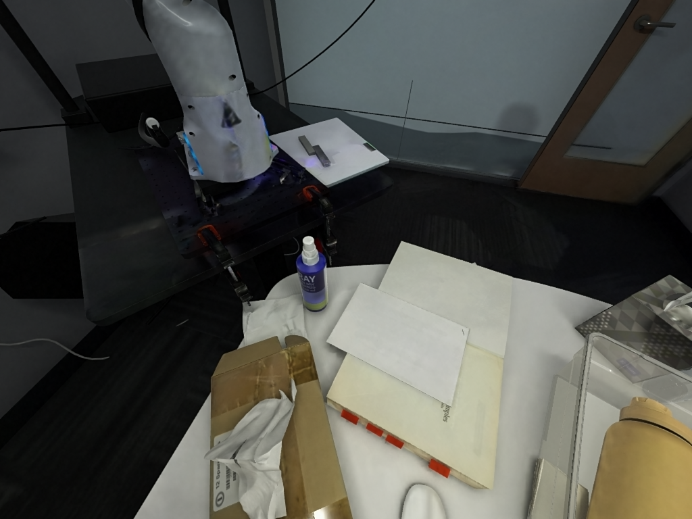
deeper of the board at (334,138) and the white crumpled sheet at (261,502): The board
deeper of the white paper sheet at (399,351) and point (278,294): Point (278,294)
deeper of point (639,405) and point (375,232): Point (375,232)
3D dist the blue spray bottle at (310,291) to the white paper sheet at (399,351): 18 cm
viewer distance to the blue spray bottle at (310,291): 46 cm
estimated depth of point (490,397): 38 cm
